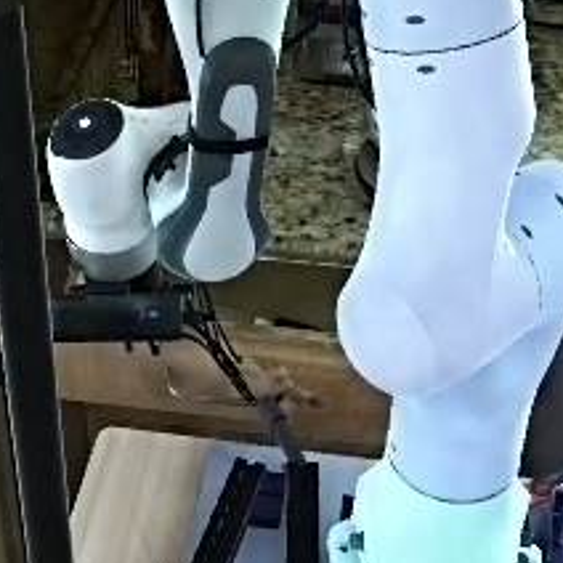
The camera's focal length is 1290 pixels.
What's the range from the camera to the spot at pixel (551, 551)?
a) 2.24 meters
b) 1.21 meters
b
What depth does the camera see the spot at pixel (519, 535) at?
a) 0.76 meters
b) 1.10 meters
b
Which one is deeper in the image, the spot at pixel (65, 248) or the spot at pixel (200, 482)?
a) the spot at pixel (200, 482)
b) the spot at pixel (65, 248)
b
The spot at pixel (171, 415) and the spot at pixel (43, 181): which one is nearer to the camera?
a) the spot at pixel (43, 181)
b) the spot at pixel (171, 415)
a
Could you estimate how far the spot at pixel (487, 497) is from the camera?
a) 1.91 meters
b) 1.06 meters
b
